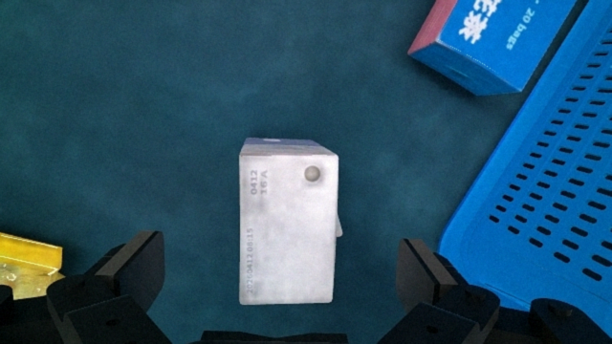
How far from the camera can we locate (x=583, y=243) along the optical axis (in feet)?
0.634

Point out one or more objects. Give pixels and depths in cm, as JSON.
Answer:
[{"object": "blue basket", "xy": [473, 235], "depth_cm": 25.5}]

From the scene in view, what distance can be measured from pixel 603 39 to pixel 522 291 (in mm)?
155

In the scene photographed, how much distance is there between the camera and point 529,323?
0.100 m

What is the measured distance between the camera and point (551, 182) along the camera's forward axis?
0.224m

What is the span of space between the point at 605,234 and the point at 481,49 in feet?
0.340

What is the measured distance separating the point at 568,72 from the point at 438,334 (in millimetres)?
236

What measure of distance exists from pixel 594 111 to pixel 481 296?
17.7cm

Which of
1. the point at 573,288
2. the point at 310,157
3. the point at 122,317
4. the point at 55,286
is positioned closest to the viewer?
the point at 122,317

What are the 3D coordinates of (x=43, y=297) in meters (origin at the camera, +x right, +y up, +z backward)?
(-0.067, -0.032, -0.103)

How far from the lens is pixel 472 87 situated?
239mm

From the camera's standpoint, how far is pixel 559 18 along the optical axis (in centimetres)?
19.9

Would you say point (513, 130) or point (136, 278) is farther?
point (513, 130)

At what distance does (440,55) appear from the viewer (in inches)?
8.49

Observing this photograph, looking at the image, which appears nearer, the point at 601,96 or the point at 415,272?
the point at 415,272

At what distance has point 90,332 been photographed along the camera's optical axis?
0.074 metres

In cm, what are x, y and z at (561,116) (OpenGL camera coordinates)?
(15.0, 3.3, -23.8)

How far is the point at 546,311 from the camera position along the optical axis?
9.8cm
